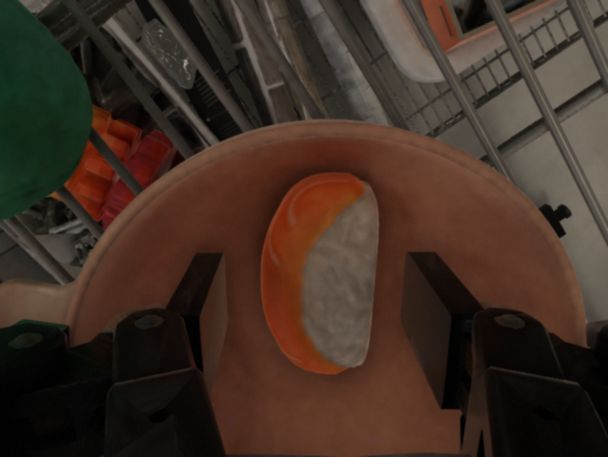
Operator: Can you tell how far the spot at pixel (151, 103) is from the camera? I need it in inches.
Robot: 5.3 in
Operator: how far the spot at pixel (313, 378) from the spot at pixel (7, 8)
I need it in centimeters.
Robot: 14.0 cm
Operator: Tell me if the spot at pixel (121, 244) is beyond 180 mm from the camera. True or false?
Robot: false
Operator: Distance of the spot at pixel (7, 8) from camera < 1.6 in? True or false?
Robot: false
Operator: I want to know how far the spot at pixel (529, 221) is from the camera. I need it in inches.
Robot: 3.8 in
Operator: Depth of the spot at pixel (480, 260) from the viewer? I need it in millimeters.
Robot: 134 mm
